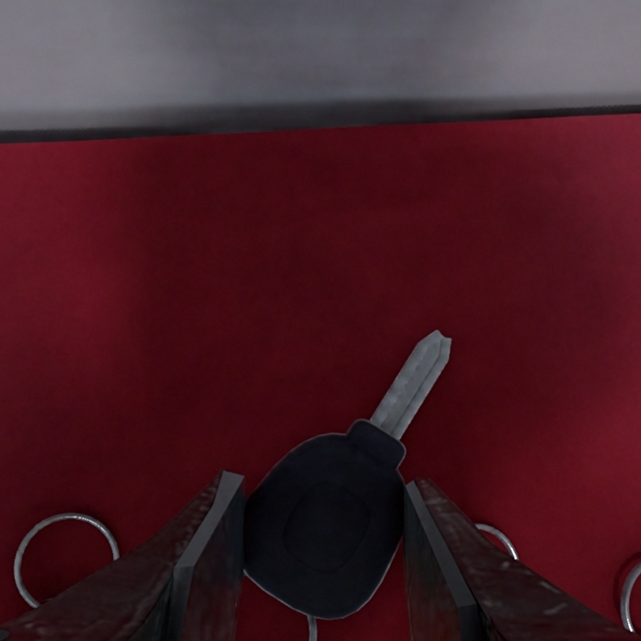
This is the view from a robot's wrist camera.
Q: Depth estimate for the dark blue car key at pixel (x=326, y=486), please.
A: About 5.7 inches
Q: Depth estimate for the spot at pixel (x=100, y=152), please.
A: About 7.4 inches
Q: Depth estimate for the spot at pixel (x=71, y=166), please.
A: About 7.4 inches
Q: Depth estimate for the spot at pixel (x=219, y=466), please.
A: About 7.4 inches
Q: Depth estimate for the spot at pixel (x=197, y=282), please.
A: About 7.5 inches
